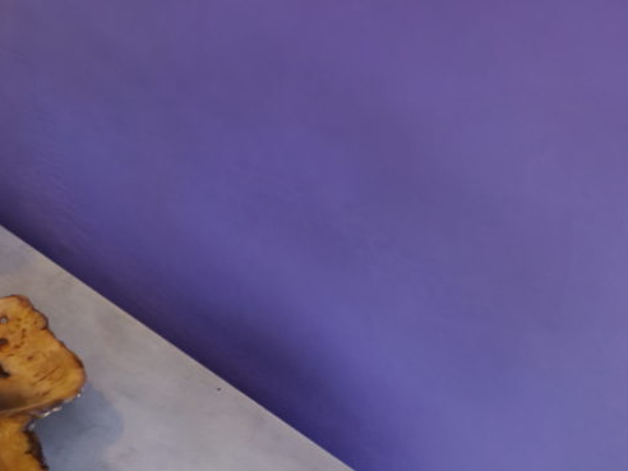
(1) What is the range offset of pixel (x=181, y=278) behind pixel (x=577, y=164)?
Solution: 30 centimetres.
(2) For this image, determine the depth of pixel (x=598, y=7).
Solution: 120 centimetres.
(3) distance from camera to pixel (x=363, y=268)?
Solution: 144 centimetres.
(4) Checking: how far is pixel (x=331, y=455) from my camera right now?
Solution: 152 centimetres.
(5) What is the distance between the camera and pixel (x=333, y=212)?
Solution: 143 centimetres.
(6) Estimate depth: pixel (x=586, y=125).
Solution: 125 centimetres.
